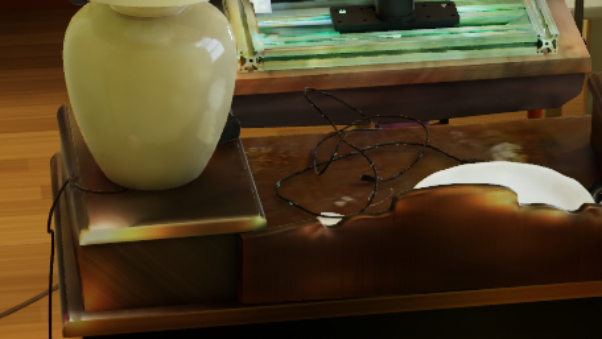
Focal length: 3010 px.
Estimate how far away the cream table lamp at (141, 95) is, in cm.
392.8
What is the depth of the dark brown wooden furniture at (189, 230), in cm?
391.6
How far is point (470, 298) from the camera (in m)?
4.03
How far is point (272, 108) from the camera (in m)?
4.67
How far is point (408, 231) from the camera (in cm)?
396.9
